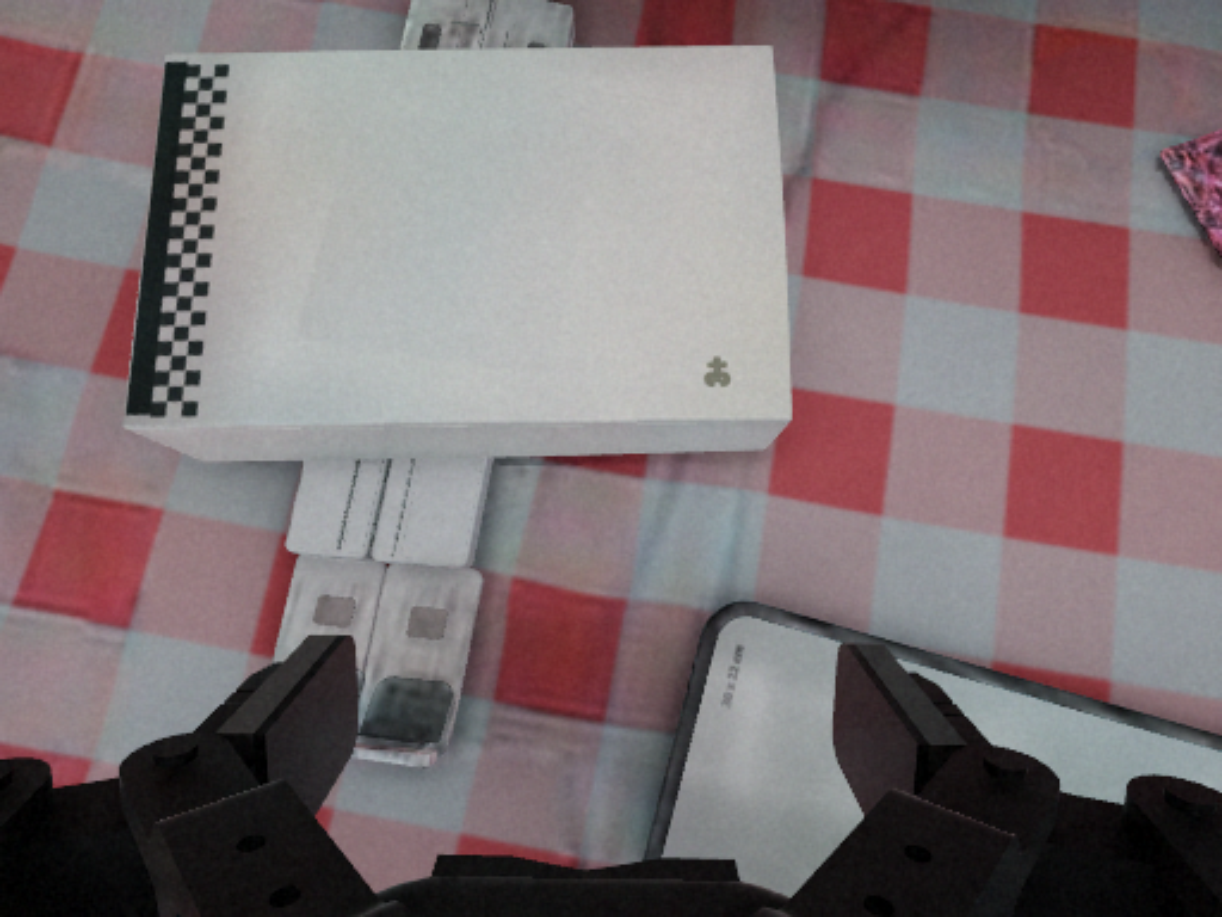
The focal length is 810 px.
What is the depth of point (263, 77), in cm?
24.4
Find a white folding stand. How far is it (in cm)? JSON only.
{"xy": [430, 562], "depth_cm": 26.1}
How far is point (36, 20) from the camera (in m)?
0.317
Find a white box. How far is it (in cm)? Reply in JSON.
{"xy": [363, 189], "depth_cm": 23.7}
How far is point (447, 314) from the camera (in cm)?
22.9
